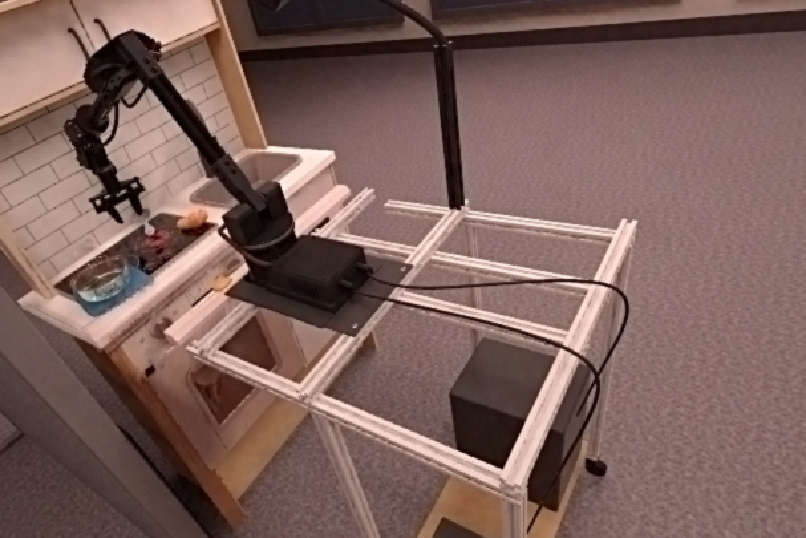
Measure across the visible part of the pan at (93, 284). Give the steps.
Actual size ≈ 9.6 cm
Edge pixels: (81, 295), (126, 259)
Apparent size = sqrt((126 - 81)^2 + (295 - 259)^2) = 58 px
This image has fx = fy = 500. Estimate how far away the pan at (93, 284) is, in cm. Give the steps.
Depth = focal length * actual size / apparent size = 500 * 9.6 / 58 = 82.8 cm
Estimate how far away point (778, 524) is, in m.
0.957
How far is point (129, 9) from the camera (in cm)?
92.8
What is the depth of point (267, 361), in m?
1.144
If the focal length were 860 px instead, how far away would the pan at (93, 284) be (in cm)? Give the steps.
Depth = focal length * actual size / apparent size = 860 * 9.6 / 58 = 142.3 cm
